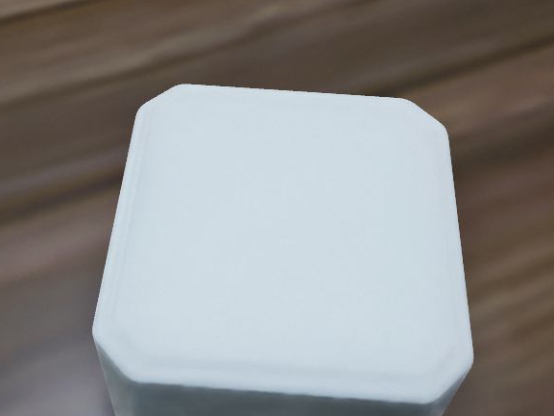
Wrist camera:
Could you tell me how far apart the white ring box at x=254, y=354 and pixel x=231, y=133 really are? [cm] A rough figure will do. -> 4
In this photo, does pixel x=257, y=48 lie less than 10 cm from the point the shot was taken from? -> No.
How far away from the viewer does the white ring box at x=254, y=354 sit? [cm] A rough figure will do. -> 10
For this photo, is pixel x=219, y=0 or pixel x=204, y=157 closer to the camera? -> pixel x=204, y=157
